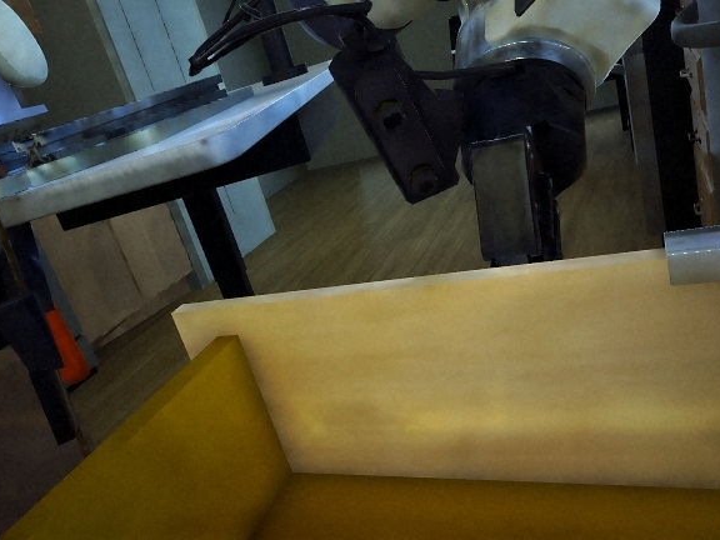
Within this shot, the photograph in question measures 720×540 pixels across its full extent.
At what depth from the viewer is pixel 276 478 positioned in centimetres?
32.6

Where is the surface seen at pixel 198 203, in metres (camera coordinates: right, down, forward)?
(-0.419, -0.173, 1.619)

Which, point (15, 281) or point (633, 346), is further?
point (15, 281)

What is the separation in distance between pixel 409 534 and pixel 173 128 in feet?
1.35

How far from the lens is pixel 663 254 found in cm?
22.5

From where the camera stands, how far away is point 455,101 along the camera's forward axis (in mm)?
399

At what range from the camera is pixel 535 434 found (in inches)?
10.71

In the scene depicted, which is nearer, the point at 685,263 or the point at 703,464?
the point at 685,263

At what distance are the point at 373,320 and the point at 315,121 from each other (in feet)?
2.59

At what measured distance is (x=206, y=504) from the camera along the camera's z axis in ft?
0.91

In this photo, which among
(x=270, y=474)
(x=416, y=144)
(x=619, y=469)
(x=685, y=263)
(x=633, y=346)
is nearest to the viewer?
(x=685, y=263)

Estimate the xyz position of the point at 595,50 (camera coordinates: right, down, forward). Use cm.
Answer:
(13.6, -12.6, 36.3)

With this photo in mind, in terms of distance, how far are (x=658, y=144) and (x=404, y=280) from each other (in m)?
1.98

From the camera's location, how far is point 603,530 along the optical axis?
0.814ft

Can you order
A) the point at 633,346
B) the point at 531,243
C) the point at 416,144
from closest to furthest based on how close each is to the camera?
the point at 633,346 → the point at 531,243 → the point at 416,144

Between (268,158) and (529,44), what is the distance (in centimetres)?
59.3

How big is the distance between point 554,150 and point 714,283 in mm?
155

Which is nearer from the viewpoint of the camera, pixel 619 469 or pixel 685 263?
pixel 685 263

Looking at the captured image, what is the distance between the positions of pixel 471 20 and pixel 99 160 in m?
0.30

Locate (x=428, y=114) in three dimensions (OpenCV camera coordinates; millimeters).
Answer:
(44, -101, 406)

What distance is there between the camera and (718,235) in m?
0.22

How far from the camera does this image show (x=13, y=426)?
5.359 ft

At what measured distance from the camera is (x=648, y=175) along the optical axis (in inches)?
79.95
